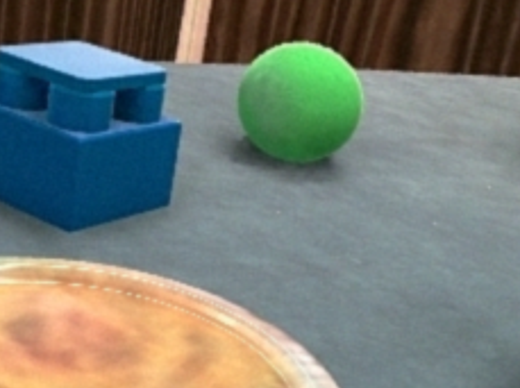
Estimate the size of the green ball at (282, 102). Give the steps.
Actual size ~ 6.4 cm
Edge pixels: (236, 102), (363, 102)
Apparent size = 363 - 236 = 127 px
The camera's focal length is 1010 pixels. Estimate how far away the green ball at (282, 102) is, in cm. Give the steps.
Depth = focal length * actual size / apparent size = 1010 * 6.4 / 127 = 50.9 cm
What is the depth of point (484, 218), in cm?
49.2
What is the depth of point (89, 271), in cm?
18.9
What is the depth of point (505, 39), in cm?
123.7
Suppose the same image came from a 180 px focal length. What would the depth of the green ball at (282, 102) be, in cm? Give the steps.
Depth = focal length * actual size / apparent size = 180 * 6.4 / 127 = 9.1 cm
